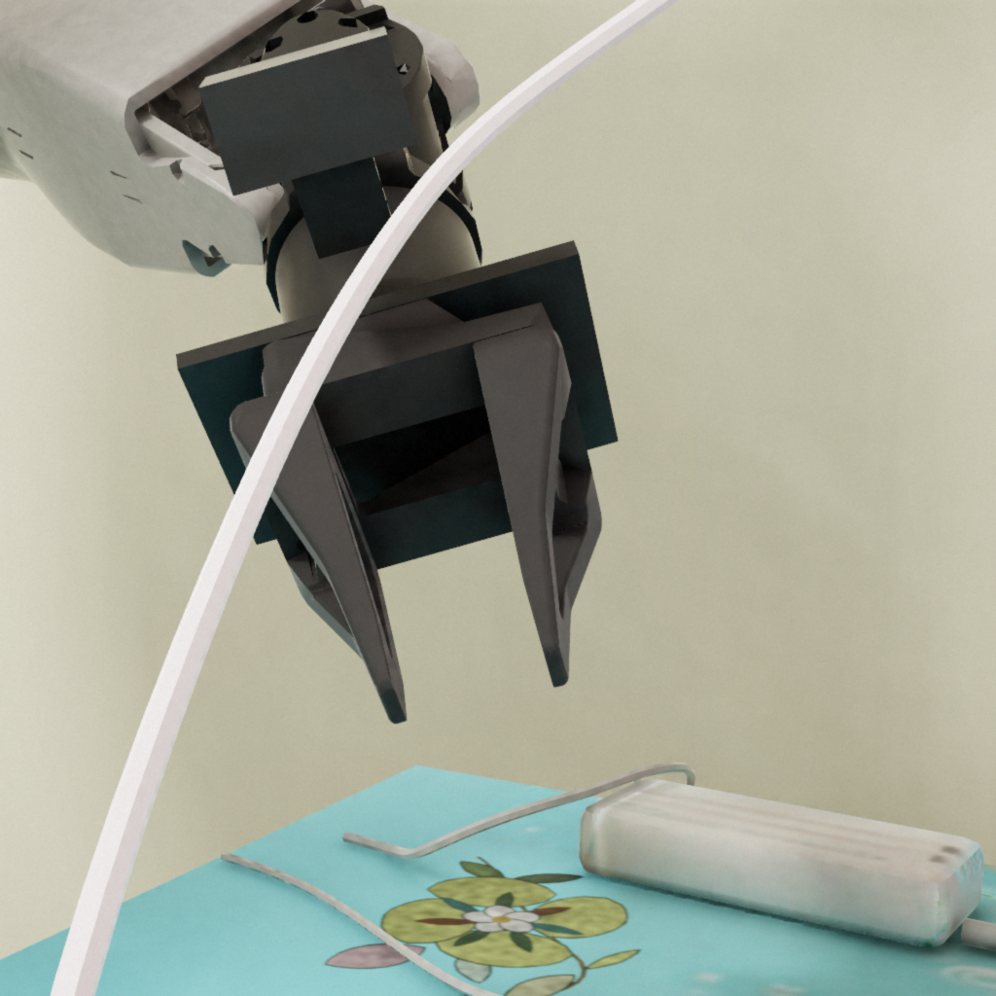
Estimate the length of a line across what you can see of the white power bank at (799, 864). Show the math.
Physical span ≈ 15.6 cm
Edge pixels: (579, 823), (980, 898)
Span in the image = sqrt((980 - 579)^2 + (898 - 823)^2) = 408 px
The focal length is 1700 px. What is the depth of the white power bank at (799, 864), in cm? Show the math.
Distance = focal length * physical span / span in the image = 1700 * 15.6 / 408 = 65.0 cm
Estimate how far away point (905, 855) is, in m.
0.642
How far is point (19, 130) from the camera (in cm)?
59.4
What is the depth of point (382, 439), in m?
0.444
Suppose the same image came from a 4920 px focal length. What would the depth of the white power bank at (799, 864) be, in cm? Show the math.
Distance = focal length * physical span / span in the image = 4920 * 15.6 / 408 = 188.1 cm
